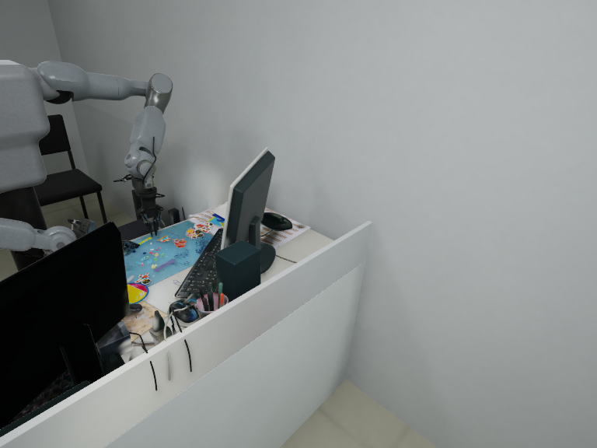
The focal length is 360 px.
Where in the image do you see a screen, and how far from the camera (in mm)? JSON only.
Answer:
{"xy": [249, 181], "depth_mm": 1112}

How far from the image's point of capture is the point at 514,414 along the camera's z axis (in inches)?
48.76

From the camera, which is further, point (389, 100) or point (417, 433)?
point (417, 433)

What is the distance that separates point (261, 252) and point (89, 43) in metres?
2.19

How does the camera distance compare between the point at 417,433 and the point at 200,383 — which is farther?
the point at 417,433

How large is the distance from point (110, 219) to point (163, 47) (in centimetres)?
165.8

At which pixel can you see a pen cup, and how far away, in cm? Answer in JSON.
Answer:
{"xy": [214, 301], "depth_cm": 105.1}

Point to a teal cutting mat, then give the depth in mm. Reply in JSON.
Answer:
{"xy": [171, 248], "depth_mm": 1407}

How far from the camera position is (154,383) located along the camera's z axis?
2.683 ft

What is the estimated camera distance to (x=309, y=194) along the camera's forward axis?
61.19 inches

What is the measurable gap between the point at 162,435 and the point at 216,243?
2.227 ft

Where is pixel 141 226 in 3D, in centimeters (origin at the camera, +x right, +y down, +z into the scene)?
(-96.3, 1.7, 222.9)

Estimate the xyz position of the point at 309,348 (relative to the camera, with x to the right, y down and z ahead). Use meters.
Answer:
(0.042, 0.466, 1.361)

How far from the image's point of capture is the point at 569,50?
83.6 cm

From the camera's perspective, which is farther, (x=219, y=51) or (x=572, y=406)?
(x=219, y=51)

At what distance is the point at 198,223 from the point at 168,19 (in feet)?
3.52

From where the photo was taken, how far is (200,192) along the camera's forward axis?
7.106 feet

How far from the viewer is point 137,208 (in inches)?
89.66

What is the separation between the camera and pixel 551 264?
1.01 metres

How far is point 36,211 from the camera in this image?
1299mm
